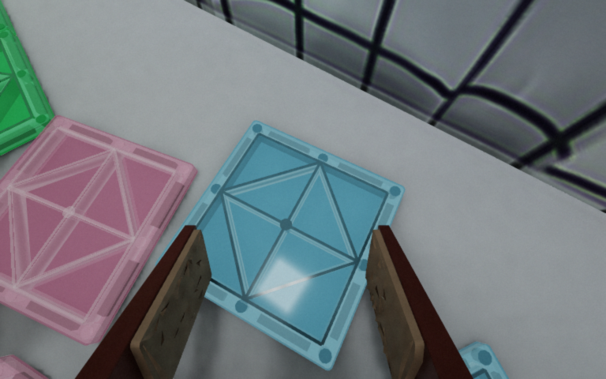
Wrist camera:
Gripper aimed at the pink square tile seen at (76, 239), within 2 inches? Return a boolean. false
